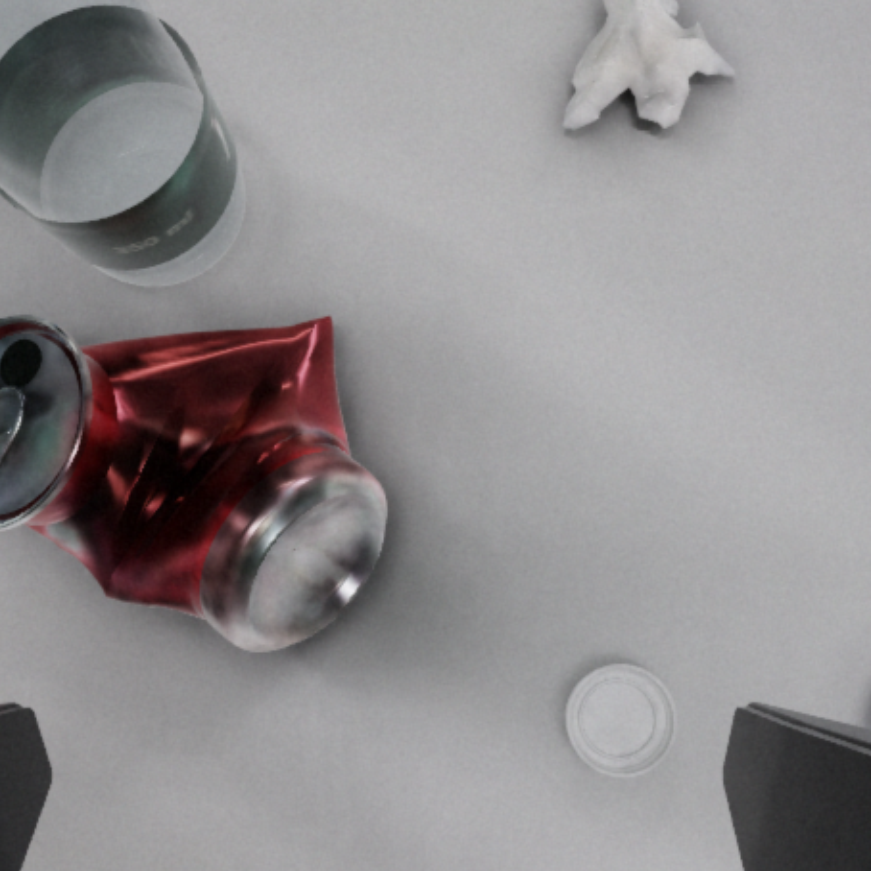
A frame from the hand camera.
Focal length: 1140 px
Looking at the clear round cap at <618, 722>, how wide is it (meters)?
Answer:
about 0.030 m
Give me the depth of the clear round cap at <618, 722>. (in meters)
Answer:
about 0.323 m
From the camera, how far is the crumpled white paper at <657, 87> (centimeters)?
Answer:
about 34.0 cm
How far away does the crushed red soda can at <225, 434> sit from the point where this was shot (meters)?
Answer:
about 0.314 m
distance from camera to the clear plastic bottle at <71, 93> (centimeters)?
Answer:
about 22.5 cm
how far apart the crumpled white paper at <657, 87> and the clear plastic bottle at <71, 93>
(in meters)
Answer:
about 0.182 m
